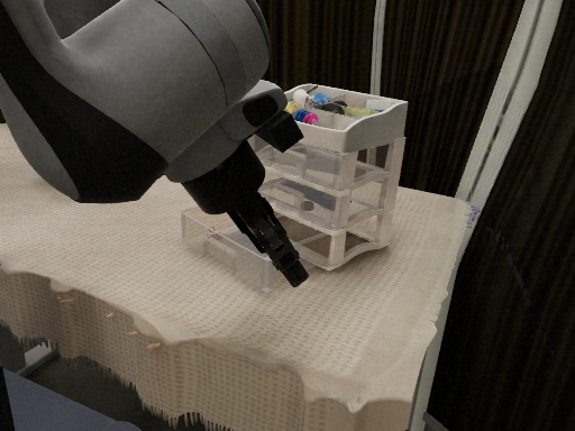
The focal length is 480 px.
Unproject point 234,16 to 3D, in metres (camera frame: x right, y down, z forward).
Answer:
(-0.033, -0.124, 0.298)

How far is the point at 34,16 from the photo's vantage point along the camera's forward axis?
23.3cm

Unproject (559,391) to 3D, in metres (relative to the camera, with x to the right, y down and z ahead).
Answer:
(0.562, 0.363, 0.992)

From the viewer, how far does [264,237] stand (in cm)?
43.6

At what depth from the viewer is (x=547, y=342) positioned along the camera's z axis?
999 millimetres

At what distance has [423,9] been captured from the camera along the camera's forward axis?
4.148ft

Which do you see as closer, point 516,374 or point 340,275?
point 340,275

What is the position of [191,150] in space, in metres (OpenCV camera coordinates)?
(-0.080, -0.054, 0.403)

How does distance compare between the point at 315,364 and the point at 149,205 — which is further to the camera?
the point at 149,205

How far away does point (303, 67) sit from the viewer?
153.3 centimetres

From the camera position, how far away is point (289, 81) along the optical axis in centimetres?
156.3

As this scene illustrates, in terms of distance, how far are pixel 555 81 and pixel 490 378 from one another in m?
0.688

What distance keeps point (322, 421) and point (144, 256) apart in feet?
1.233

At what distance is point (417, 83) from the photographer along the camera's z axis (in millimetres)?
1322

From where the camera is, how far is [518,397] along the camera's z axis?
1.081 meters

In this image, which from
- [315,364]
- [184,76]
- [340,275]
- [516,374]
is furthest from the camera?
[516,374]

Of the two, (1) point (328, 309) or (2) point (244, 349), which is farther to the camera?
(1) point (328, 309)

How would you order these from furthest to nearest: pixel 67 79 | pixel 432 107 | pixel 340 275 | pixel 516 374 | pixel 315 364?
1. pixel 432 107
2. pixel 516 374
3. pixel 340 275
4. pixel 315 364
5. pixel 67 79

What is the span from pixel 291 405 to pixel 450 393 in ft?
2.884

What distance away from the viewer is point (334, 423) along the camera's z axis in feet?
1.639

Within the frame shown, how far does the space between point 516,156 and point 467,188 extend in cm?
12.4

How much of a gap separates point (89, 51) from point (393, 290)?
53.2cm

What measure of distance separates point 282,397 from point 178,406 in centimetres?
14.1
